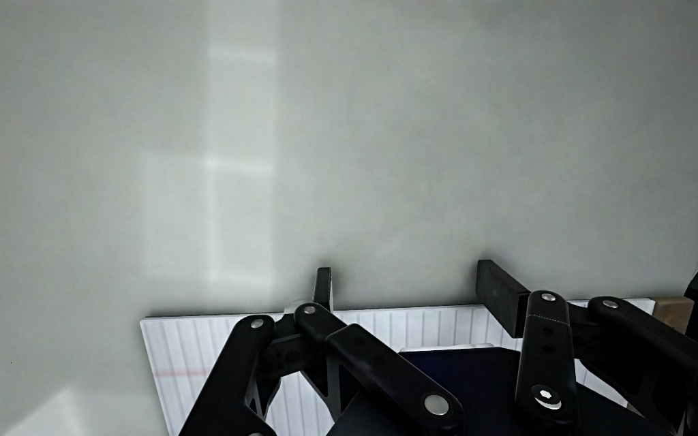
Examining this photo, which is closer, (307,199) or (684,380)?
(684,380)

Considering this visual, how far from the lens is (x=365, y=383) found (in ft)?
0.252

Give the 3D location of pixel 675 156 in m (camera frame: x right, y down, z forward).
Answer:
(0.159, -0.030, 0.144)

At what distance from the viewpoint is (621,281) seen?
0.529ft

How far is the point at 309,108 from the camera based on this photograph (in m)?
0.136

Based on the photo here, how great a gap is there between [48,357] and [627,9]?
1.119ft

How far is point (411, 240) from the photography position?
0.154 metres

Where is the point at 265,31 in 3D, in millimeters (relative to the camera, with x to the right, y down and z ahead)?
(-36, -81, 127)

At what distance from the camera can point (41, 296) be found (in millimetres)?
159

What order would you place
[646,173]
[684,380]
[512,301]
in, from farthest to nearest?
[646,173] → [512,301] → [684,380]

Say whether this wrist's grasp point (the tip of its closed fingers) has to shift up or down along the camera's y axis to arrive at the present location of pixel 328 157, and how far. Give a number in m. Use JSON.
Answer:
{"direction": "up", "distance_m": 0.060}

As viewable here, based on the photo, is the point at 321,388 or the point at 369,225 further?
the point at 369,225

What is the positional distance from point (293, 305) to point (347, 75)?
104 mm

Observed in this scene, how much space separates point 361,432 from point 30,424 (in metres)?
0.242

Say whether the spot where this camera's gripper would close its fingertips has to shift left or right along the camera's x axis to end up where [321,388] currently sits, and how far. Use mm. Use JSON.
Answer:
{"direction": "left", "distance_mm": 40}

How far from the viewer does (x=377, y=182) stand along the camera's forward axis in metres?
0.146

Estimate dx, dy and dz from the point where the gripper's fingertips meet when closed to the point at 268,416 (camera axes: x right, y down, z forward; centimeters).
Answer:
(-7.7, 8.8, 0.7)

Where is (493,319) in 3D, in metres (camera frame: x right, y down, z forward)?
(0.079, 0.055, 0.161)

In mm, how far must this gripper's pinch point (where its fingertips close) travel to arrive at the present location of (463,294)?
36

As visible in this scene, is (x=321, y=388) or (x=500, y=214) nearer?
(x=321, y=388)

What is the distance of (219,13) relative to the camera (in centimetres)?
12.5

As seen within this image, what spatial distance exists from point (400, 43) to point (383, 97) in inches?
0.92

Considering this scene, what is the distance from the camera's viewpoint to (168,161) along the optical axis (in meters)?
0.141

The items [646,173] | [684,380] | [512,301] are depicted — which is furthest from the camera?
[646,173]

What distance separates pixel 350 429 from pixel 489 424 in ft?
0.104

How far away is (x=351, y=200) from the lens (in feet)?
0.485

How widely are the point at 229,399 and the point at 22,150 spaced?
0.524ft
